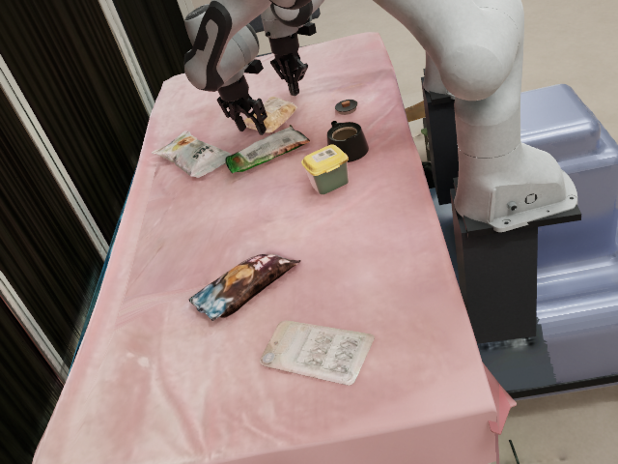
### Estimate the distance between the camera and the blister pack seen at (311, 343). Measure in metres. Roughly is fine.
1.03 m.

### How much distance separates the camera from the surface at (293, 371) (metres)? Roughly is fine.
1.01 m.

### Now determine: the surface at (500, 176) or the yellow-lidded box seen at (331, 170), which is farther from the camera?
The yellow-lidded box seen at (331, 170).

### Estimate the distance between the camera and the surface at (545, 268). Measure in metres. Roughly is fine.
1.50 m.

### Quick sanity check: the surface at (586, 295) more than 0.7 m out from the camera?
Yes.

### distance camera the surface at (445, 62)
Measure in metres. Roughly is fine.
0.93 m.

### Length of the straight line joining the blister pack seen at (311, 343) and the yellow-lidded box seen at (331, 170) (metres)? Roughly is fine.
0.43 m.

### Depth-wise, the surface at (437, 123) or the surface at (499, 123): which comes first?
The surface at (499, 123).

